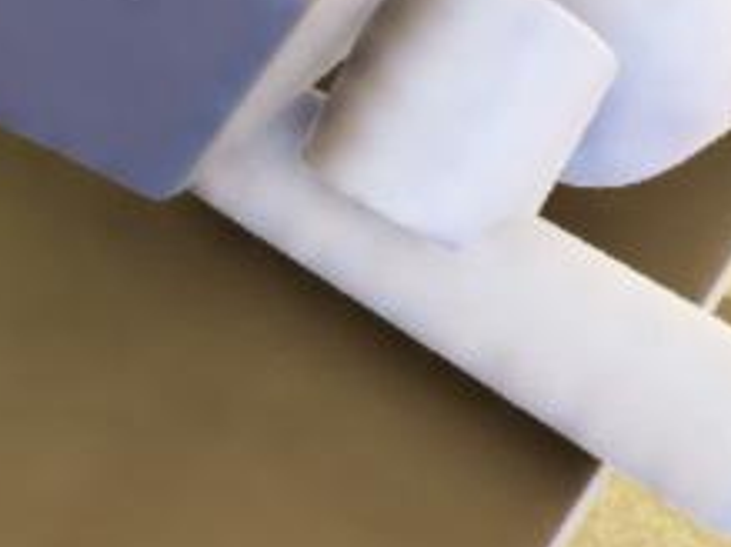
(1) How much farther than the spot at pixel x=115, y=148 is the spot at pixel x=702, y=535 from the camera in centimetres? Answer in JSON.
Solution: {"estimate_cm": 97}
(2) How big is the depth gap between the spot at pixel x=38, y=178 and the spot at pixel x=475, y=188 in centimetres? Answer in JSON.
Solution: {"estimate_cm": 2}
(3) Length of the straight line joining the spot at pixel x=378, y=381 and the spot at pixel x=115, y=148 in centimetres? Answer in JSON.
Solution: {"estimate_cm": 3}
